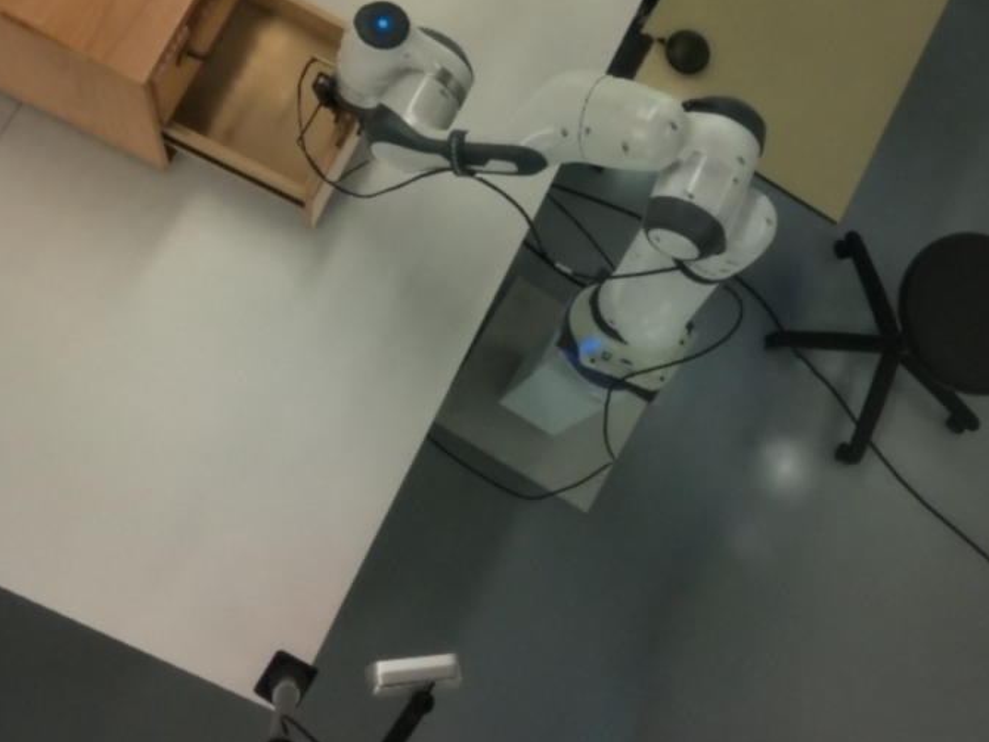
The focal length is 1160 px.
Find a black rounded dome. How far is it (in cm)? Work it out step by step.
Pixel: (690, 46)
Edge pixels: (664, 52), (709, 52)
Size in the image = 709 − 664 = 45 px
Real size ≈ 8.4 cm
Distance = focal length × real size / size in the image = 1160 × 8.4 / 45 = 216.5 cm
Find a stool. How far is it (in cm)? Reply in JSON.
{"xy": [946, 317], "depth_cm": 245.3}
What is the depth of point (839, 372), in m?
2.916
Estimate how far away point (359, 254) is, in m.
1.906
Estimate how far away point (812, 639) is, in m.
2.785
